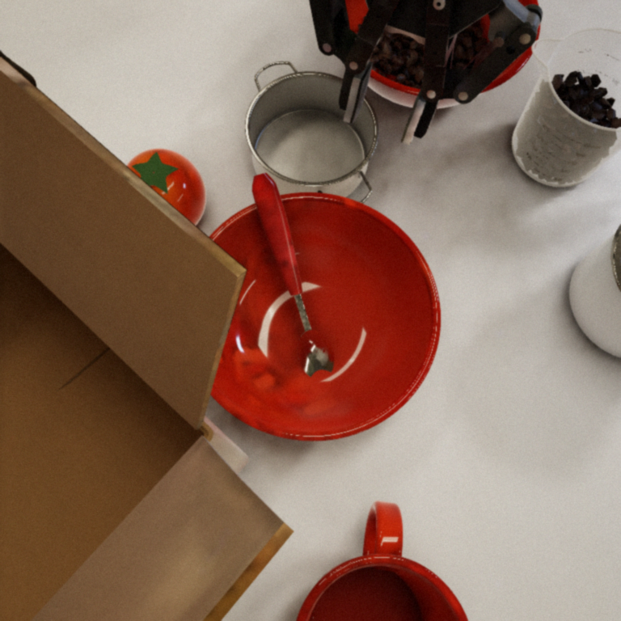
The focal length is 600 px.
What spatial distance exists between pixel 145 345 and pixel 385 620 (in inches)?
10.19

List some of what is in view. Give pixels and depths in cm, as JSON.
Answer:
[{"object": "red spoon", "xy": [319, 359], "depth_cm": 40.7}]

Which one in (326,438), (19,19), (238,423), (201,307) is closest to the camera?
(201,307)

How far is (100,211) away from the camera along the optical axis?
0.553 feet

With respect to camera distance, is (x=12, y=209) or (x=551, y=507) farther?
(x=551, y=507)

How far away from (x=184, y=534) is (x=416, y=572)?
17.9cm

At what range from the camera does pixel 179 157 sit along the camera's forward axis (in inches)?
16.43

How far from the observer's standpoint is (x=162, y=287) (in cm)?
17.2

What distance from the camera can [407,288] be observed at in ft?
1.298

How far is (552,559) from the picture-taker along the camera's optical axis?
0.381 meters

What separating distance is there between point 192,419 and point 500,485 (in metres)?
0.254

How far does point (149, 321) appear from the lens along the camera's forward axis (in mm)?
191

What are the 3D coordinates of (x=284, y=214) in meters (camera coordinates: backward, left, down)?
(-0.384, 0.017, -0.062)

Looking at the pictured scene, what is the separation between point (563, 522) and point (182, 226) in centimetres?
35.0

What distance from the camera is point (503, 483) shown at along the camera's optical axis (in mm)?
395

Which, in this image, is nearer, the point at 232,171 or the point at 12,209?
the point at 12,209

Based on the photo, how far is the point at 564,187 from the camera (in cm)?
46.7

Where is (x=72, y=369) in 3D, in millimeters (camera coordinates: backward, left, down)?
(-401, 160, 39)
